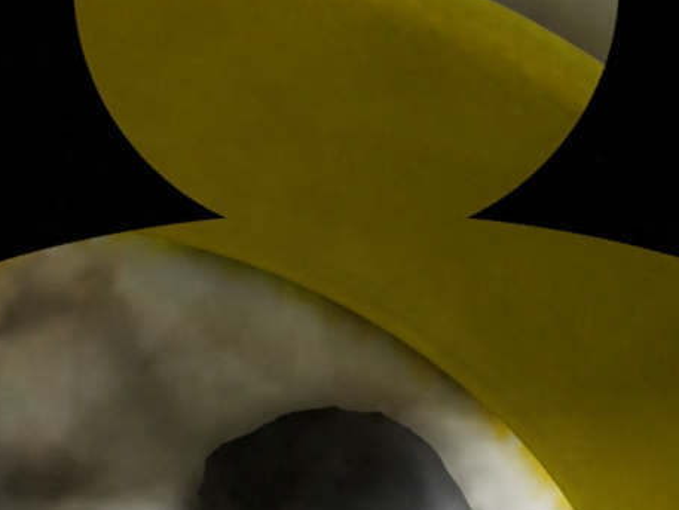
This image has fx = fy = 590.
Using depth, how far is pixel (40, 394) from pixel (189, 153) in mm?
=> 59 mm.
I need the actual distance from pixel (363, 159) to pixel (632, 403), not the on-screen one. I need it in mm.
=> 68 mm.
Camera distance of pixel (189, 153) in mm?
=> 107 mm.
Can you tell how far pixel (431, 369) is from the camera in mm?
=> 129 mm.
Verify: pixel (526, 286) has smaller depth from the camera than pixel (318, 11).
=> No.
